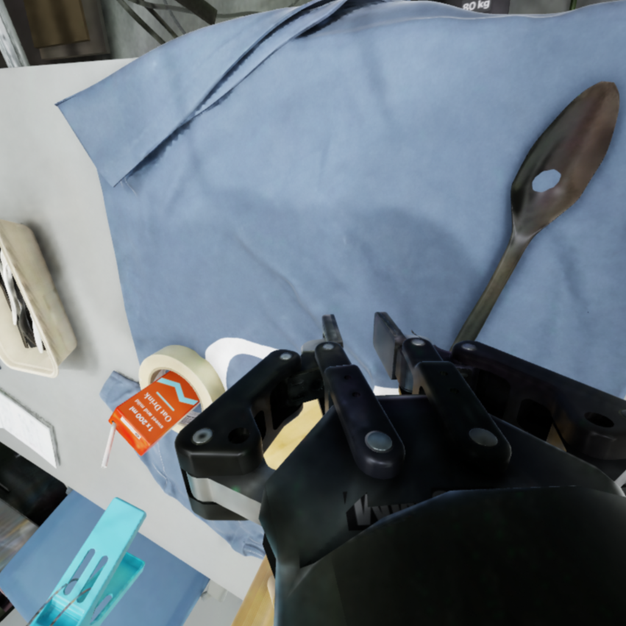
- Which sits closer to the camera, the red drink carton at 132,421 or point 476,181, in this frame?
- point 476,181
- Of the white notepad at 5,404 and the dark plastic spoon at 563,141, which one is farther from the camera?
- the white notepad
- How far is point 612,68 from where the picture was taken?
- about 15.1 cm
- Determine whether point 207,65 is located at a distance greater than 50 cm from the camera. Write 1 for yes and 0 for no.
- 0
- What's the z-distance of the beige food tray at 51,320 from the camera?
- about 38.0 cm
- In this photo, does point 619,252 lie less than 30 cm from the point the shot was taken from? Write 1 for yes and 0 for no.
- 1
